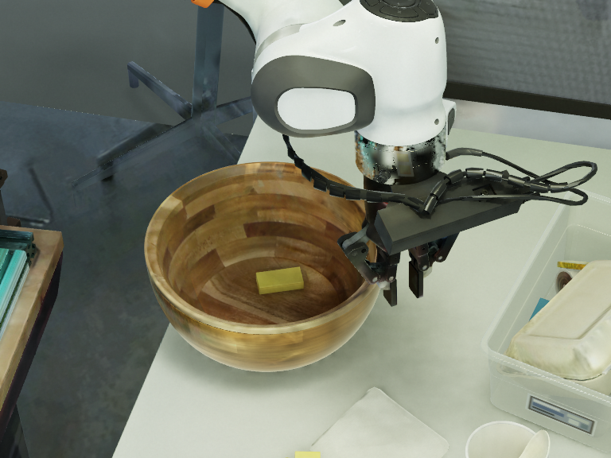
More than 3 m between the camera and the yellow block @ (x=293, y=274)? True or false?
False.

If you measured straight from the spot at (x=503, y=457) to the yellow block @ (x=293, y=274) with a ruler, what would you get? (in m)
0.40 m

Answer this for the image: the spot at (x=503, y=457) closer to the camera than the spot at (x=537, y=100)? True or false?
True.

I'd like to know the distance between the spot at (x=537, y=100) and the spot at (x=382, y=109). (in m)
0.82 m

